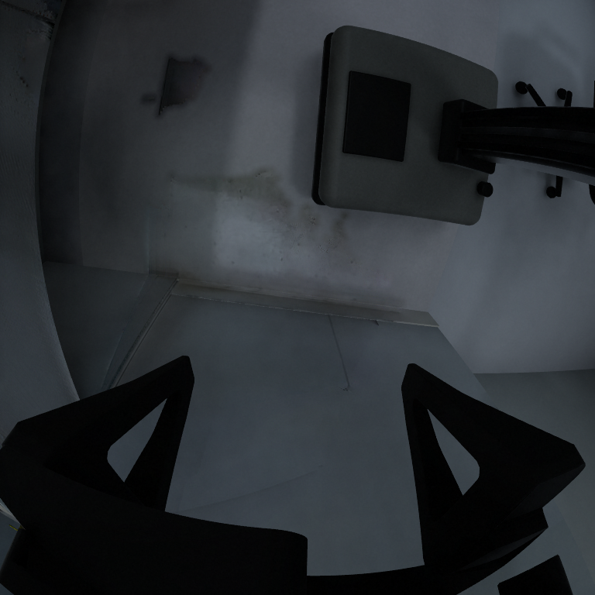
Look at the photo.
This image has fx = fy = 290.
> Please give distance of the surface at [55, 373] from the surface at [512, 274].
~144.4cm.
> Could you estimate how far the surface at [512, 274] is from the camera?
~101.2cm.
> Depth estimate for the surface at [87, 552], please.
~2.6cm.
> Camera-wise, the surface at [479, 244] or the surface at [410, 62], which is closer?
The surface at [410, 62].
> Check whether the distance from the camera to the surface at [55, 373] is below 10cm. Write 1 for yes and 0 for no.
0
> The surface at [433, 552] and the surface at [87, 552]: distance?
~9.8cm.
